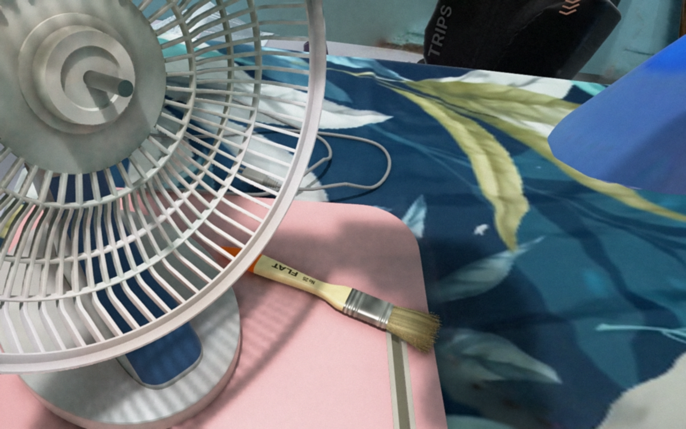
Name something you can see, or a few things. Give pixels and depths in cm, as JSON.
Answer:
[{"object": "paint brush", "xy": [407, 319], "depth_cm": 50.0}, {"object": "electric fan", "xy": [78, 292], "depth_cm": 31.4}, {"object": "grey power cord", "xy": [370, 141], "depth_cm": 72.5}]

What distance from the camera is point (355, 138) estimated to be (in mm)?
725

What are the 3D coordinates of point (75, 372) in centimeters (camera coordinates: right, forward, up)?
(-20.0, 41.4, -11.8)

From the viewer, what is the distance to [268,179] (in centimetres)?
61.1

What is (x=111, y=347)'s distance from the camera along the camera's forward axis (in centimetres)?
30.5

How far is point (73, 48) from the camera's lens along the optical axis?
0.869 ft

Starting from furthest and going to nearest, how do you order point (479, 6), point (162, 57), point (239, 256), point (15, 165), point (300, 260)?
point (479, 6) → point (300, 260) → point (239, 256) → point (162, 57) → point (15, 165)

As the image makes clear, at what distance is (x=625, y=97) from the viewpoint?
15.6 cm

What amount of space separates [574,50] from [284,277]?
0.936 m

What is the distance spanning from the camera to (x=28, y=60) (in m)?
0.261

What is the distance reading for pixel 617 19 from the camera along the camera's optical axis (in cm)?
123.1

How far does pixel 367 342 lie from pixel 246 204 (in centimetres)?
20.1

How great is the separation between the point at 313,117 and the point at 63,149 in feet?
0.507

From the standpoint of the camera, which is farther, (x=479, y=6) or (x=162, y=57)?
(x=479, y=6)

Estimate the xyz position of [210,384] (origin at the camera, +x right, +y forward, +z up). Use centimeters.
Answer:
(-10.2, 42.7, -13.1)

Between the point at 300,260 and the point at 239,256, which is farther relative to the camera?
the point at 300,260

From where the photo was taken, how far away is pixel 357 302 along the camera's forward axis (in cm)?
50.8

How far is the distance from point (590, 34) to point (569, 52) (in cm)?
5.3
